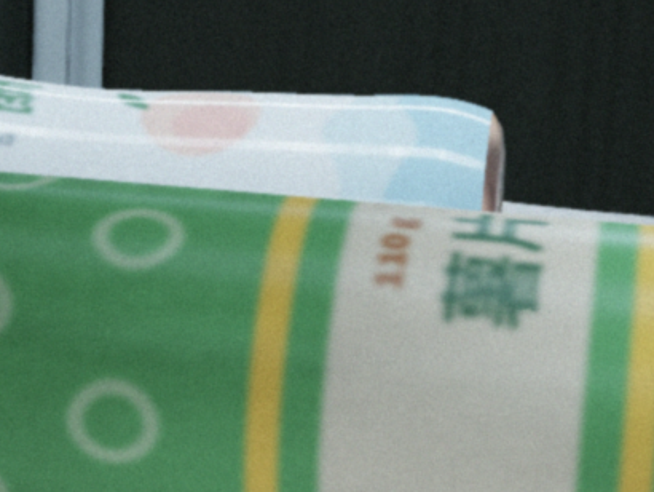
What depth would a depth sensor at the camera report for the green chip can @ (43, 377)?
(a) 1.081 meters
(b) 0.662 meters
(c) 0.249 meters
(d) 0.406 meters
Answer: (d)
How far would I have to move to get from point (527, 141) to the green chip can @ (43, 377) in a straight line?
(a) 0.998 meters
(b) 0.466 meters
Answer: (a)
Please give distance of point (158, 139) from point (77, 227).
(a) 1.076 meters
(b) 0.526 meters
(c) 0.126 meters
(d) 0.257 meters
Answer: (c)
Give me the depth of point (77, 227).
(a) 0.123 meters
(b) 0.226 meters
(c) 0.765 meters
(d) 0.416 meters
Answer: (d)
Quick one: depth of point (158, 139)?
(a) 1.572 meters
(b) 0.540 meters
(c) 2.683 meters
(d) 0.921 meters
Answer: (b)
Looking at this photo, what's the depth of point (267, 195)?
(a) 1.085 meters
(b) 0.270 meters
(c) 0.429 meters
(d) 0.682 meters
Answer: (c)
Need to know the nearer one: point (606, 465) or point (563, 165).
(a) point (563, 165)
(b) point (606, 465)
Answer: (b)
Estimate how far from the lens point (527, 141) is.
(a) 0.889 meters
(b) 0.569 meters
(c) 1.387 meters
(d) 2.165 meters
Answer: (c)
